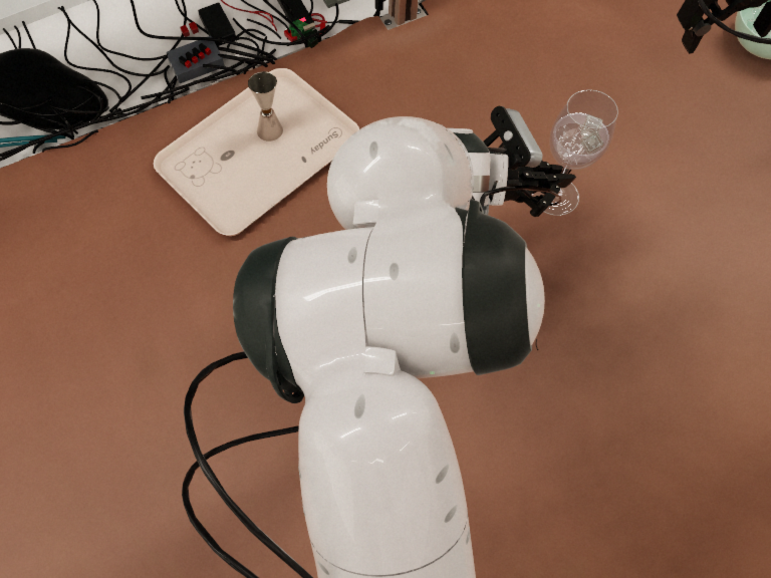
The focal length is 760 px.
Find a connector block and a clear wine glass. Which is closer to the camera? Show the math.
Connector block: at (182, 62), depth ≈ 136.6 cm
Clear wine glass: at (574, 143), depth ≈ 98.2 cm
Comparison: 98.2 < 136.6
Answer: clear wine glass
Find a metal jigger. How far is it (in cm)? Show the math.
Position in the image: (262, 90)
Edges: (261, 71), (269, 141)
Size in the image = √((269 − 261)² + (141 − 71)²) = 70 px
True size ≈ 12.4 cm
Depth = focal length × true size / size in the image = 760 × 12.4 / 70 = 134.6 cm
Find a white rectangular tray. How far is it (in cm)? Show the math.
Position in the image: (226, 169)
Edges: (187, 201), (322, 96)
Size in the image = √((322 − 187)² + (201 − 96)²) = 171 px
True size ≈ 30.2 cm
Depth = focal length × true size / size in the image = 760 × 30.2 / 171 = 134.2 cm
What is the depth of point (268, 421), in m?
1.083
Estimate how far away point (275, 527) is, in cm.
101.7
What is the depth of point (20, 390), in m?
1.130
